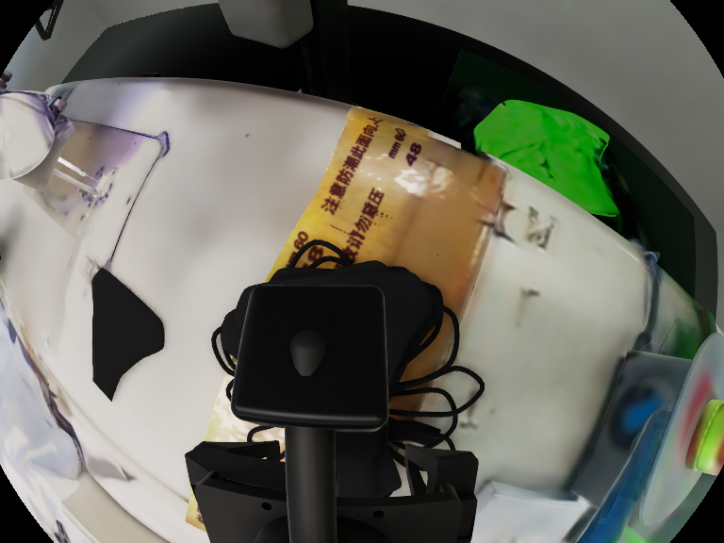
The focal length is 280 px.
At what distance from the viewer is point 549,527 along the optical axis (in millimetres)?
197

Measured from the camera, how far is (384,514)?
0.073 m

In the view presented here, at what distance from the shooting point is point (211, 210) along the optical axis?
27.2 cm

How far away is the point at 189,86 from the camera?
0.300 meters

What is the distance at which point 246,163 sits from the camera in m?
0.280

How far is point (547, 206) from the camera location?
0.281 m

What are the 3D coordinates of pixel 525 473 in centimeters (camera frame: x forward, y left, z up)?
(23.7, -19.5, -24.2)

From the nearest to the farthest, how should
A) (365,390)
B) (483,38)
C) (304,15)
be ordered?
(365,390), (304,15), (483,38)

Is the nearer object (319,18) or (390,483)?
(390,483)

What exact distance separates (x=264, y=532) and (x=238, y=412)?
56mm

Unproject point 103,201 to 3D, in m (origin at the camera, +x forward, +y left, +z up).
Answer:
(0.274, 0.369, 0.100)

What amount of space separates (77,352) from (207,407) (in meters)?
0.247

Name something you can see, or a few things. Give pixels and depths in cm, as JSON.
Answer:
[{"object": "cardboard strip", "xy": [439, 223], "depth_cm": 26.5}, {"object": "white sewing machine", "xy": [106, 189], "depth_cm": 27.7}]

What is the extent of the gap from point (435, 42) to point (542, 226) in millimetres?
1548

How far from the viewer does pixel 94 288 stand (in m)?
0.254

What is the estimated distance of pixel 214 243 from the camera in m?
0.267

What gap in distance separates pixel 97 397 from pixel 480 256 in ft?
1.688

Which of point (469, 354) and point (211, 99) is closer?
point (469, 354)
